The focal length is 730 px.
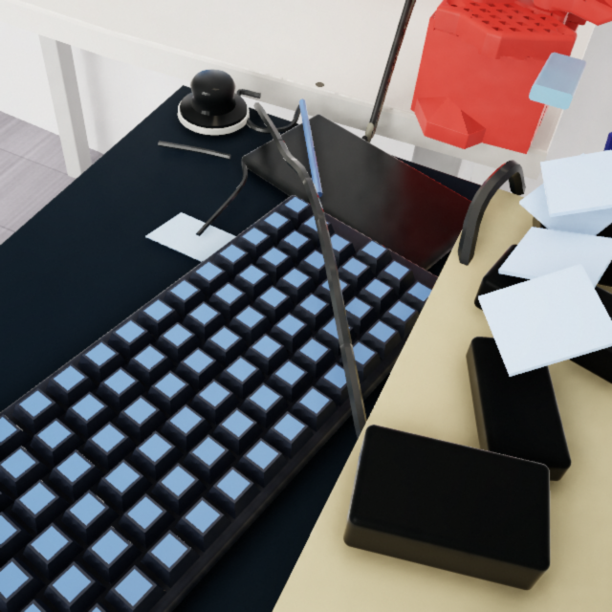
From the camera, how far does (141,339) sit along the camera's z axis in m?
0.361

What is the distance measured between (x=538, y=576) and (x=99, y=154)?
5.159 ft

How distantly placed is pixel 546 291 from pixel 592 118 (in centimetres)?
91.0

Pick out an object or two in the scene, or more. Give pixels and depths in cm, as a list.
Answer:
- black dome (211,108): 50.6 cm
- paper (190,246): 43.4 cm

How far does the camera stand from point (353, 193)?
1.539 ft

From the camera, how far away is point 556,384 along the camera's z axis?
0.302m

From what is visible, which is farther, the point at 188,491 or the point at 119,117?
the point at 119,117

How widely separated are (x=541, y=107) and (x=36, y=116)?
1456 millimetres

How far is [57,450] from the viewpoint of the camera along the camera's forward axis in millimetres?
316

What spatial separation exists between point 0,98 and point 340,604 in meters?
1.729

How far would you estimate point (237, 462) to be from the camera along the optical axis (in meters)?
0.327

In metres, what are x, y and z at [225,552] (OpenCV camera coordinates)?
(-0.034, 0.105, 0.309)

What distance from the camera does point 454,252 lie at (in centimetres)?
35.0

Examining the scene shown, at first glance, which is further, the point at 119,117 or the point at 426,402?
the point at 119,117

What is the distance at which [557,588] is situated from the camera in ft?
0.801

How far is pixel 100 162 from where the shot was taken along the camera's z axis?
1.590 feet

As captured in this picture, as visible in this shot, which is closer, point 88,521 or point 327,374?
point 88,521

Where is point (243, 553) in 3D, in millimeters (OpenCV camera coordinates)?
(-27, 107, 314)
